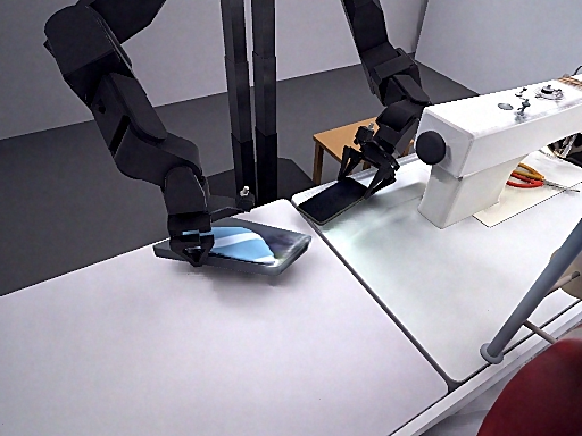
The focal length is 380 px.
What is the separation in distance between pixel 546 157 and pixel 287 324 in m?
0.851

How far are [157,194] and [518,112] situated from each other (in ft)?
5.711

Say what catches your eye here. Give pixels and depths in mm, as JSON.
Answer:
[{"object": "white sewing machine", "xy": [459, 177], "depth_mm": 699}, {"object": "black phone", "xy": [327, 198], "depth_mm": 808}, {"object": "dark grey box", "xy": [294, 248], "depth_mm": 656}]

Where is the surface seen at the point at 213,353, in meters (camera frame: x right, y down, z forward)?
(-0.119, 0.207, 0.576)

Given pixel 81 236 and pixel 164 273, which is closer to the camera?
pixel 164 273

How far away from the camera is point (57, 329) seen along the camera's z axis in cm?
59.9

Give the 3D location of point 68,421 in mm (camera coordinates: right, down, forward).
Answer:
(-295, 271, 501)

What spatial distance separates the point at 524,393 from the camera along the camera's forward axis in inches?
15.68

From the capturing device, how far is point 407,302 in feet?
2.140

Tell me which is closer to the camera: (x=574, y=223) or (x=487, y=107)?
(x=487, y=107)

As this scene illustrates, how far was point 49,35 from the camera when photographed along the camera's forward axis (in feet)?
1.903

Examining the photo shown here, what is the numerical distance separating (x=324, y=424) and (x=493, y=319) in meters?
0.337

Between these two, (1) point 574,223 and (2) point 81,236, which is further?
(2) point 81,236

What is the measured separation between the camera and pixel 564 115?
2.419 feet

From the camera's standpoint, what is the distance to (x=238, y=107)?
1.195m

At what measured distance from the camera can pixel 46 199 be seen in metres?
1.964

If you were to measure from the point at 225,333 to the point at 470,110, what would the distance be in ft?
1.922

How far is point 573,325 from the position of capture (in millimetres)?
732
